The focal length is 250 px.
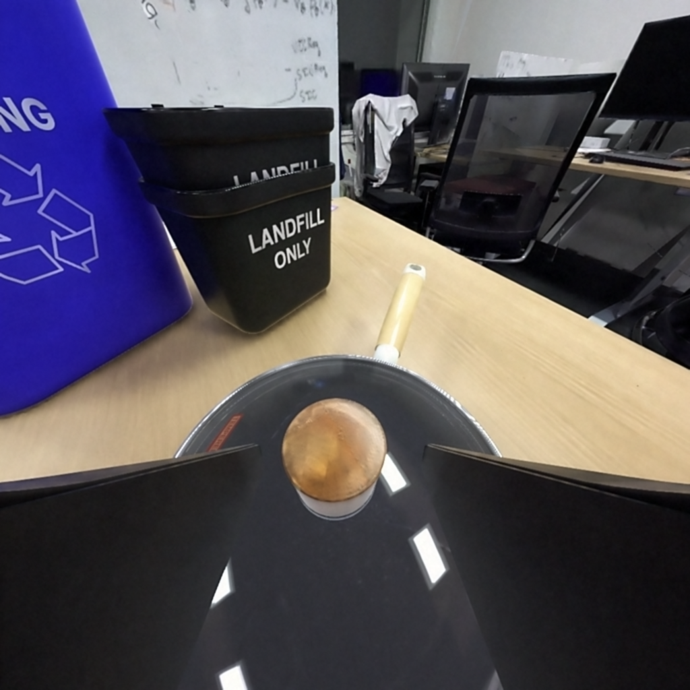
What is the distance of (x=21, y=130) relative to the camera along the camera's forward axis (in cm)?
17.9

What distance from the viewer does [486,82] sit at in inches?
35.61

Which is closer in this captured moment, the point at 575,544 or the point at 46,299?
the point at 575,544

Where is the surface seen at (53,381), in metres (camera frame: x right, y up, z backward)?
(-0.290, -0.037, -0.247)

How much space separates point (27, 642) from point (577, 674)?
0.067 m

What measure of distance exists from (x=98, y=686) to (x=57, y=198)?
0.314 metres

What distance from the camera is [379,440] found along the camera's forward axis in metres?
0.085

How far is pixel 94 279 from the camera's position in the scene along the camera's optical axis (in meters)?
0.245

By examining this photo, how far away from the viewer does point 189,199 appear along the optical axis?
0.196 m

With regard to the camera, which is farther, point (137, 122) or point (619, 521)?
point (137, 122)

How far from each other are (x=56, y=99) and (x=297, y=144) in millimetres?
179

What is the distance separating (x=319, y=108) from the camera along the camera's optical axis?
23.5cm

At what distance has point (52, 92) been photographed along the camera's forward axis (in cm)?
18.4

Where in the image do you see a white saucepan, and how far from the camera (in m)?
(397, 329), 0.206 m

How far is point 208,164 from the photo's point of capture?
7.39 inches

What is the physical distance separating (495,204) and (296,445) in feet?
4.992

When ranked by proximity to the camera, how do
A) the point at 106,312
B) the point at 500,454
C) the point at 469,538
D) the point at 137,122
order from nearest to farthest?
the point at 469,538 → the point at 500,454 → the point at 137,122 → the point at 106,312

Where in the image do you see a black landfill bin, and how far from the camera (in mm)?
(264, 135), 205 mm

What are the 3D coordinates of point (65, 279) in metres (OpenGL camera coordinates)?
(-0.255, 0.060, -0.226)
